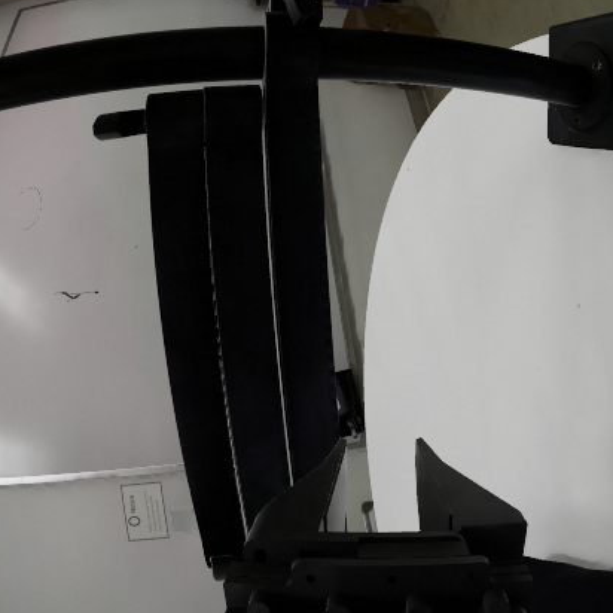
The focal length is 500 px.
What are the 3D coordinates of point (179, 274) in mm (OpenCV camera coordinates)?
(-55, -14, 211)

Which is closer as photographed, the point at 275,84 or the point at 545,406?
the point at 275,84

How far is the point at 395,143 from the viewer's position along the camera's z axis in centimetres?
199.9

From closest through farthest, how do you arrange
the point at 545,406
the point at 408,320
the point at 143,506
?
the point at 545,406 < the point at 408,320 < the point at 143,506

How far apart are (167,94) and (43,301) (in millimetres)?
1660

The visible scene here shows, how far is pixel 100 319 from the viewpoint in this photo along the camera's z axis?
5.265 ft

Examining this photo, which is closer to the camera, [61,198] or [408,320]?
[408,320]

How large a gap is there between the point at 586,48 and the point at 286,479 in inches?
11.41

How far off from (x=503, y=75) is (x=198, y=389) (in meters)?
0.218

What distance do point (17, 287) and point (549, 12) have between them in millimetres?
1969

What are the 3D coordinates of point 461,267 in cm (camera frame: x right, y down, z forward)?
(14.4, -3.8, 44.5)

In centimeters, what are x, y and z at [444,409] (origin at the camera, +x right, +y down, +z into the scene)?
(14.7, 11.0, 50.7)

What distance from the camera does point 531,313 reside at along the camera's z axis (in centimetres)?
33.6

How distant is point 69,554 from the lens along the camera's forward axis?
4.415ft

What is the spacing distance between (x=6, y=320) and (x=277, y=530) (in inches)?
70.56

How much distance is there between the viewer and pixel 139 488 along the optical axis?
4.748 ft

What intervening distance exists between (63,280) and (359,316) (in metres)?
1.068

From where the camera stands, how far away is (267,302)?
0.212 metres

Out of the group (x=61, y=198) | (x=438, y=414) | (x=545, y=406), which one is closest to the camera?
(x=545, y=406)

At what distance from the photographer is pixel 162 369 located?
5.160ft

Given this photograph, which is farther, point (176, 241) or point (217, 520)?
point (217, 520)

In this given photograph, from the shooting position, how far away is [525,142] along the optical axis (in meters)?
0.323

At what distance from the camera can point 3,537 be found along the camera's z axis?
1329mm
